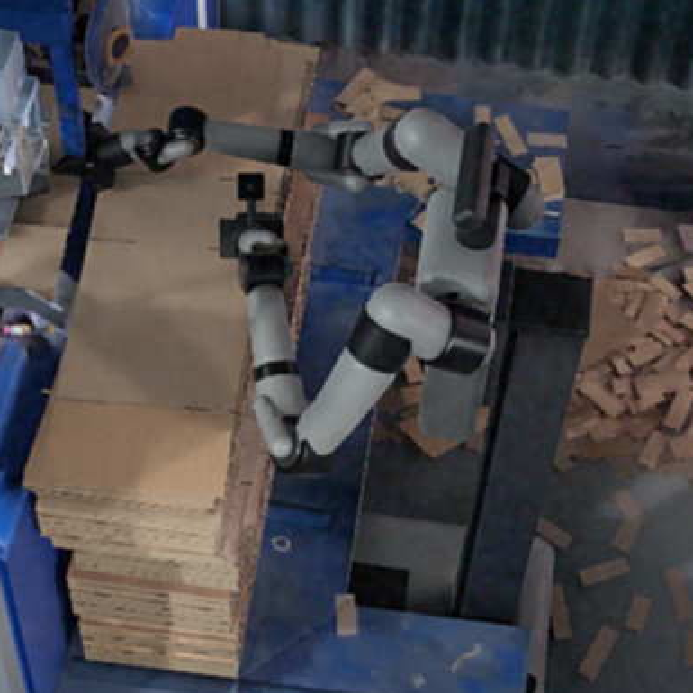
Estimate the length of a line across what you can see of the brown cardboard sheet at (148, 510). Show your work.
Physical size: about 27.2 cm
Opposite edges: (36, 506), (222, 514)
Apparent size = sqrt((222 - 36)^2 + (514 - 506)^2) = 186 px
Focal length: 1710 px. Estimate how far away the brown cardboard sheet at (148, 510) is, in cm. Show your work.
Depth = focal length * physical size / apparent size = 1710 * 27.2 / 186 = 250.1 cm
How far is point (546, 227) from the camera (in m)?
3.769
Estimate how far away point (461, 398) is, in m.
2.607
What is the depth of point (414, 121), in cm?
250.1
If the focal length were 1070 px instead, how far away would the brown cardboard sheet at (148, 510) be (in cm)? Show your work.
Depth = focal length * physical size / apparent size = 1070 * 27.2 / 186 = 156.5 cm
